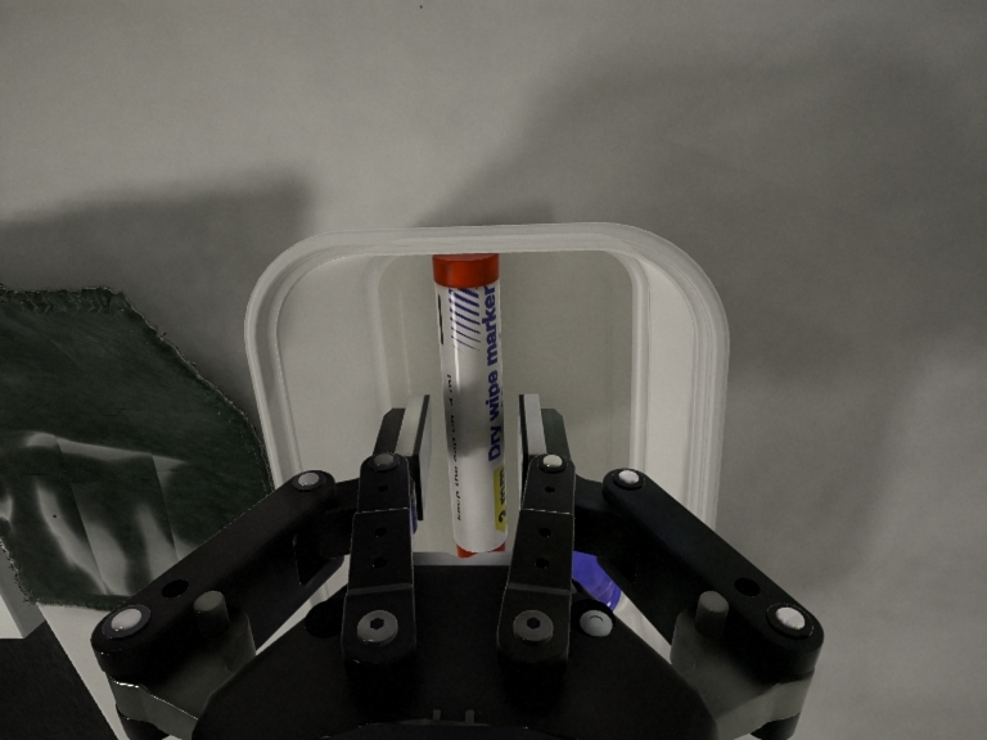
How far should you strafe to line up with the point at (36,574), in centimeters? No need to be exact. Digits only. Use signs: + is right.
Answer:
-18
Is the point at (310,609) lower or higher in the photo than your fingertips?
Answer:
lower
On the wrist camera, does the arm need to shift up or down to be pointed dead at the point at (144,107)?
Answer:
up
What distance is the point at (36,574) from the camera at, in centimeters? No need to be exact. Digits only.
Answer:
25
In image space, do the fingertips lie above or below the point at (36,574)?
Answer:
above
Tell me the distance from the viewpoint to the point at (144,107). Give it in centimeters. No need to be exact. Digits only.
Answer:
18
